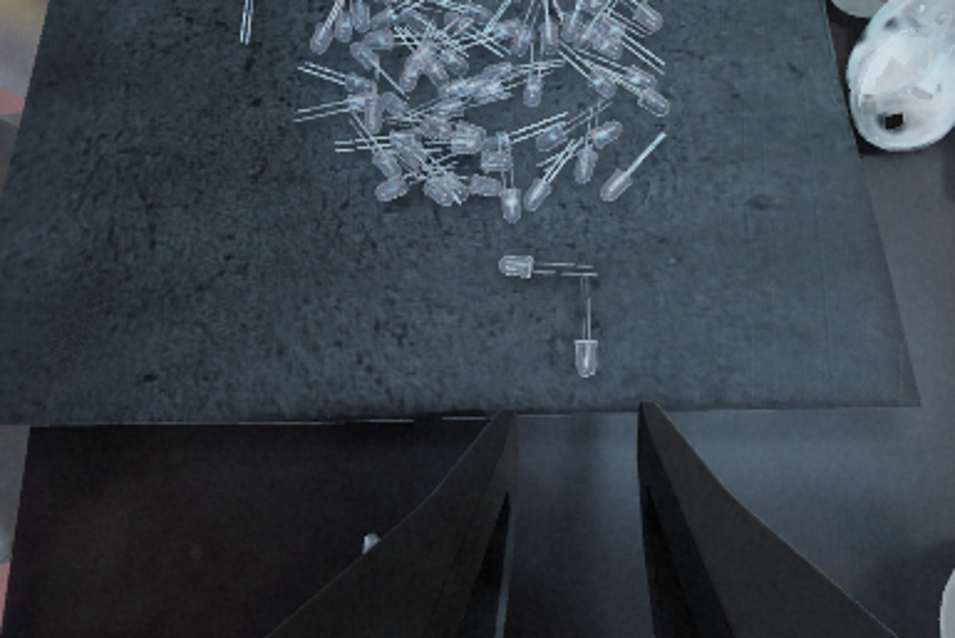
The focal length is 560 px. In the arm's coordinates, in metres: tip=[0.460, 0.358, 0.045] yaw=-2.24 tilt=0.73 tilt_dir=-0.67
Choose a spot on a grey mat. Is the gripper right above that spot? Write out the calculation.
Grey mat: at (239, 291)
Where the gripper would land: (577, 420)
Offset right in the picture: about -0.095 m
Offset up in the picture: about 0.033 m
Picture right, in the arm's axes = (cos(yaw), sin(yaw)) = (cos(-2.24), sin(-2.24)) = (-0.620, -0.784)
Picture up, in the arm's axes = (-sin(yaw), cos(yaw)) = (0.784, -0.620)
Move = offset right * picture right + offset up * picture up = -0.095 * (-0.620, -0.784) + 0.033 * (0.784, -0.620) = (0.085, 0.054) m
Target = tip + move = (0.460, 0.358) + (0.085, 0.054) = (0.545, 0.412) m
Distance to move = sqrt(0.085^2 + 0.054^2) = 0.101 m
Lined up (within 0.02 m)? 0.101 >= 0.02, so no
